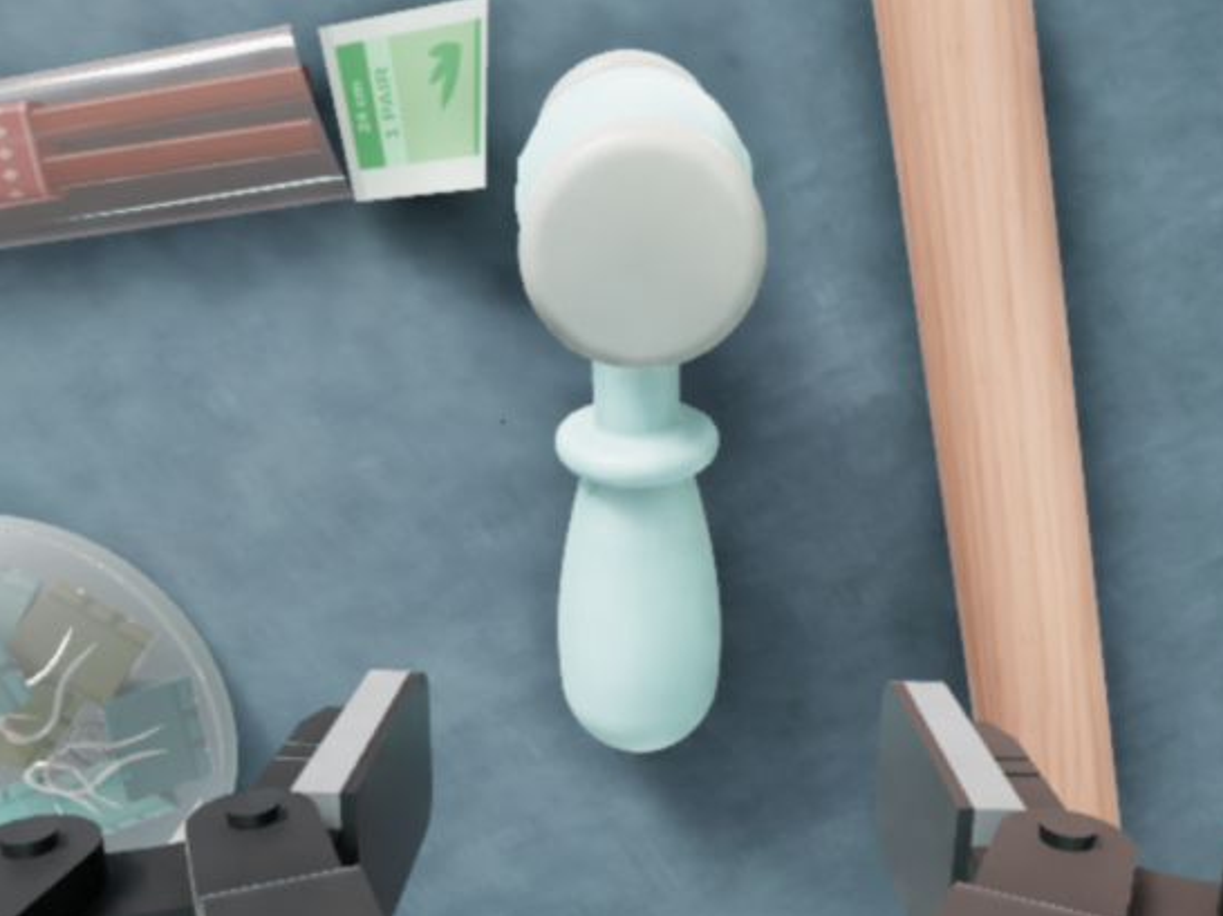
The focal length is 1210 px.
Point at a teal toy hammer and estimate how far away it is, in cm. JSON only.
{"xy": [619, 142], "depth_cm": 15.5}
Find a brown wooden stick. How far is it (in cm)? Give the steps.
Pixel: (986, 368)
Edge pixels: (927, 385), (1070, 369)
Size in the image = √((1070 − 927)² + (385 − 369)²) = 144 px
Actual size ≈ 2.5 cm
Depth = focal length × actual size ÷ size in the image = 1210 × 2.5 ÷ 144 = 21.0 cm
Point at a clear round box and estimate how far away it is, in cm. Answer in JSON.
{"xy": [70, 543], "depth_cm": 24.6}
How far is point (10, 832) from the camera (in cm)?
10.7
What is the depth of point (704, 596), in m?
0.222
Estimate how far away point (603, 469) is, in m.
0.203
